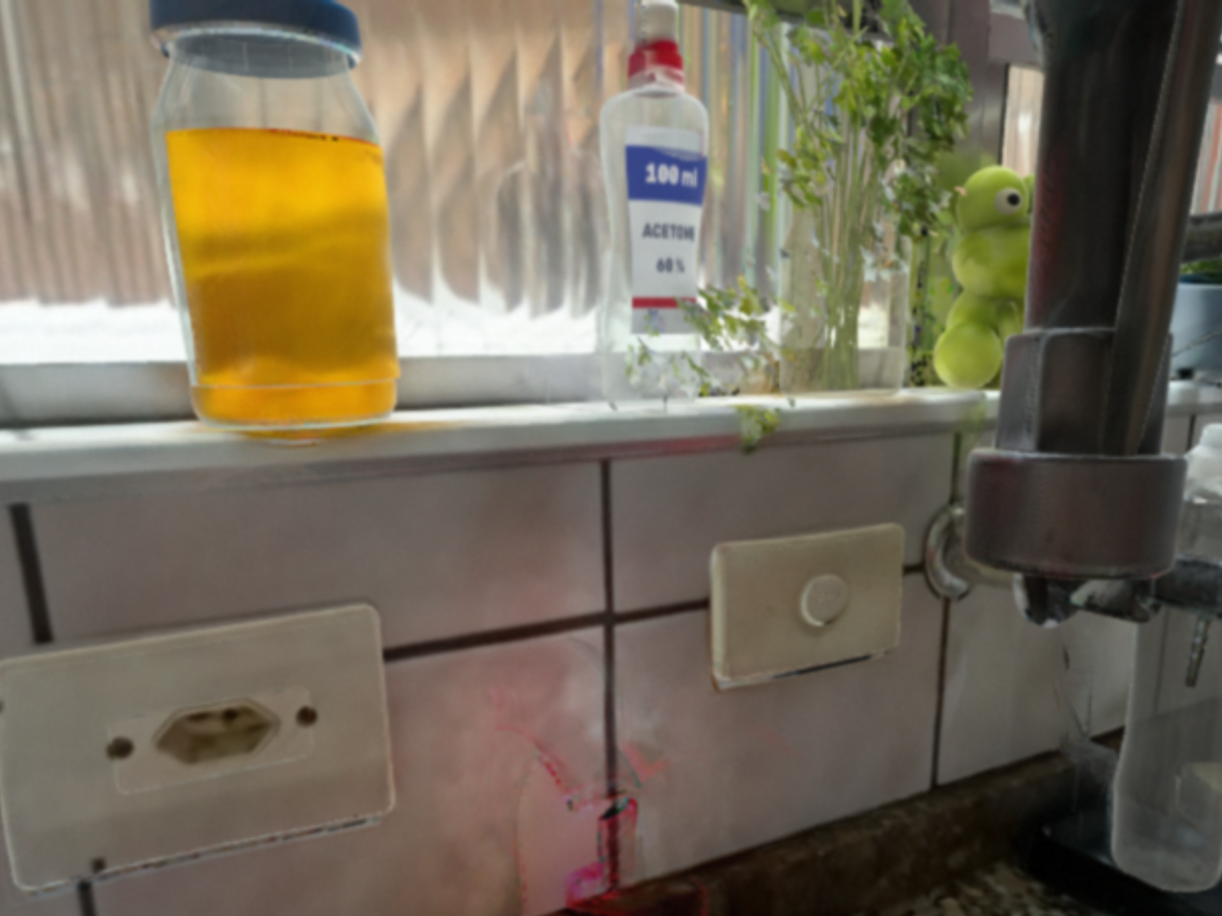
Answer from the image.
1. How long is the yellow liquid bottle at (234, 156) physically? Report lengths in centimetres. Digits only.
11.9
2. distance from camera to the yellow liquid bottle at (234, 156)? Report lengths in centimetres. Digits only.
29.8
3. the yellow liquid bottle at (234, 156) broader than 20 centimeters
No
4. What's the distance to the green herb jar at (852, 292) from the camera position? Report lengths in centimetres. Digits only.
44.4
